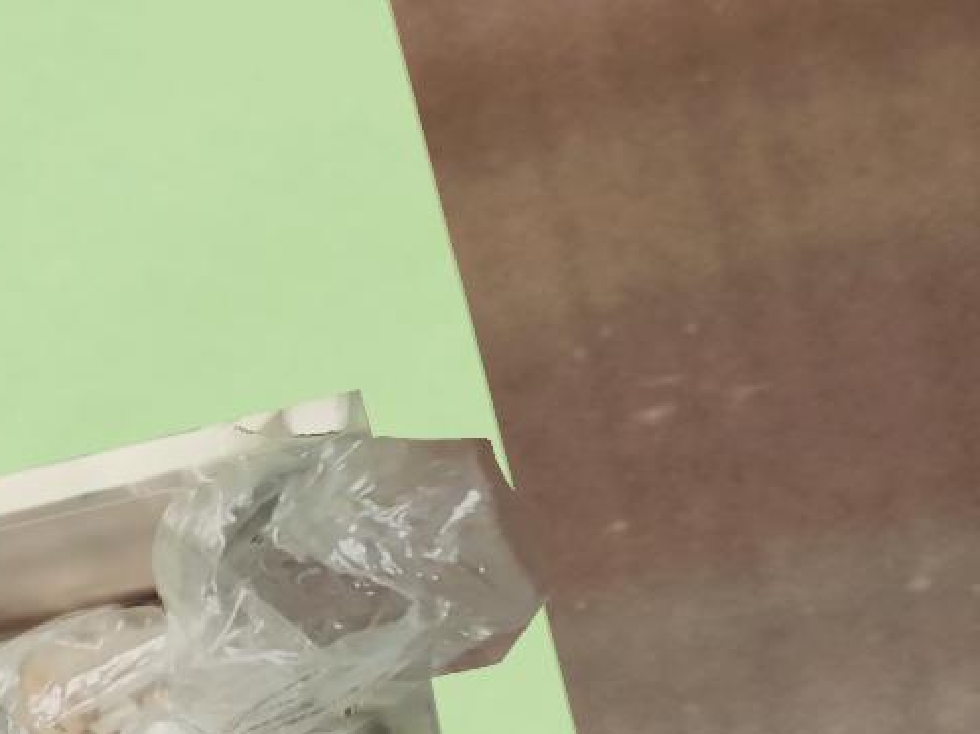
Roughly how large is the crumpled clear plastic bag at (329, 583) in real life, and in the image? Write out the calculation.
True span ≈ 28.5 cm
Edges: (160, 667), (515, 492)
Span in the image = √((515 − 160)² + (667 − 492)²) = 396 px
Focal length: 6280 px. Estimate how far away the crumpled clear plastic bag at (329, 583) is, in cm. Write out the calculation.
Depth = focal length × true span ÷ span in the image = 6280 × 28.5 ÷ 396 = 452.0 cm
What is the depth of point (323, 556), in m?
4.419
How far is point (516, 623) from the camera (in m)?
4.464
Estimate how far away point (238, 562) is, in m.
4.433
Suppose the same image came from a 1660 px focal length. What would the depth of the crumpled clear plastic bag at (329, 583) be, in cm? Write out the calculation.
Depth = focal length × true span ÷ span in the image = 1660 × 28.5 ÷ 396 = 119.5 cm
